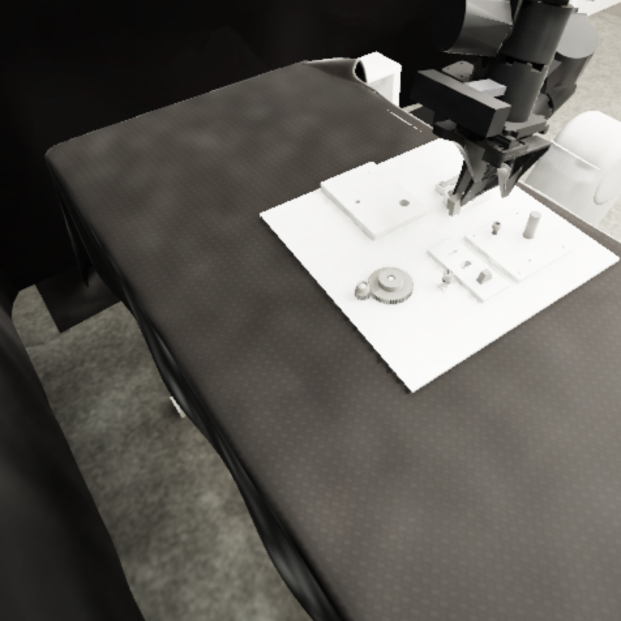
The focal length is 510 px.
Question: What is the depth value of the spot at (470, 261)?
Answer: Around 69.8 centimetres.

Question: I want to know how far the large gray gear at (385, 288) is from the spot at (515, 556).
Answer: Around 34.0 centimetres.

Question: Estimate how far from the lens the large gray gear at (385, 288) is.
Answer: Around 66.8 centimetres.

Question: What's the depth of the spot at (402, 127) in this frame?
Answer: Around 94.6 centimetres.

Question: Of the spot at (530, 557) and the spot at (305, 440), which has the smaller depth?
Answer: The spot at (530, 557).

